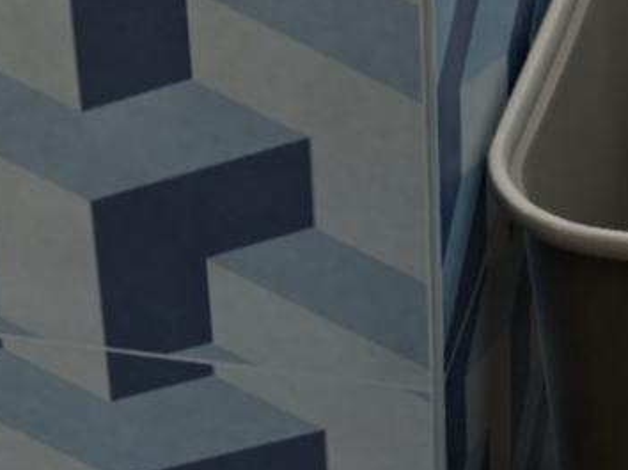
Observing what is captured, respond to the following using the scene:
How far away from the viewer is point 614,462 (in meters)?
1.06

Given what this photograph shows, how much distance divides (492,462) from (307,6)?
0.786ft

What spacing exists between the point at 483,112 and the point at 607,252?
2.69 inches

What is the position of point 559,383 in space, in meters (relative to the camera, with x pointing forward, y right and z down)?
(1.059, 0.079, 0.048)

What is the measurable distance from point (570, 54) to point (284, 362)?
0.494 feet

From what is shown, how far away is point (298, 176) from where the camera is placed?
973 millimetres

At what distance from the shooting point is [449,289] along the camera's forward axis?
3.295 ft

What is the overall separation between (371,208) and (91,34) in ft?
0.32

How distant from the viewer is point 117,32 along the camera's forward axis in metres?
0.96

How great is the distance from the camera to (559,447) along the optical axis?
108.9cm

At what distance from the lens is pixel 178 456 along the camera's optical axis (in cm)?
105.2

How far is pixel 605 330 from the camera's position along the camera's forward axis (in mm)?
1021

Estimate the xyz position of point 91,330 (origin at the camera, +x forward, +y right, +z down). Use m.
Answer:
(1.029, -0.070, 0.030)

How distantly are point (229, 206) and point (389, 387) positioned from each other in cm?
7.8

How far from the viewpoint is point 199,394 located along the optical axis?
1.03m

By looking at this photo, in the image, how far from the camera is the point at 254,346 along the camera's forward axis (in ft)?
3.33

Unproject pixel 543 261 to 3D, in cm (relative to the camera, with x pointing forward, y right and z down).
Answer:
(102.2, 7.1, 0.8)
